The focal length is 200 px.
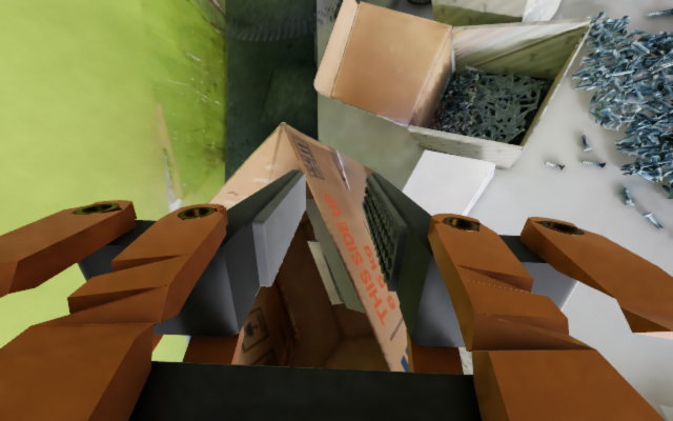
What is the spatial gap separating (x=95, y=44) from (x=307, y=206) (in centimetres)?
67.1

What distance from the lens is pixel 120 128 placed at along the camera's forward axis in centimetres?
50.7

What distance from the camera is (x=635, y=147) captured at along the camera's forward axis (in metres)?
0.22

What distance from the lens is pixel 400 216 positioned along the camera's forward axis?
5.6cm

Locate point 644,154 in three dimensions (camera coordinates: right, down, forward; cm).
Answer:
(32.9, -6.0, 21.9)

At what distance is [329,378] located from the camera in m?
0.02

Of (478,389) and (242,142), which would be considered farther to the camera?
(242,142)

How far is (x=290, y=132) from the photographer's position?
201mm

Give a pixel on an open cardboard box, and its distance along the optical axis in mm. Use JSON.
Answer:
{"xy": [391, 87], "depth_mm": 272}

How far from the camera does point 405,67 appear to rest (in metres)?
0.27

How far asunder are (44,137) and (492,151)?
2.621 feet

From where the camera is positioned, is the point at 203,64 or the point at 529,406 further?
the point at 203,64

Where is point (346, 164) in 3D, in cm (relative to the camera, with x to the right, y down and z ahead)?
(1.4, -6.3, 28.1)

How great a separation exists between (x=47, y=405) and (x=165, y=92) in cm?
82.5

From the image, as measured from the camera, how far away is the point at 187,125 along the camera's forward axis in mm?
631

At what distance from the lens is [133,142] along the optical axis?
20.65 inches

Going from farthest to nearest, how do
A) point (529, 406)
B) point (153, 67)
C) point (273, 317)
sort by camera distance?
point (153, 67) > point (273, 317) > point (529, 406)

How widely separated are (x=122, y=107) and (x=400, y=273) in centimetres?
76.7
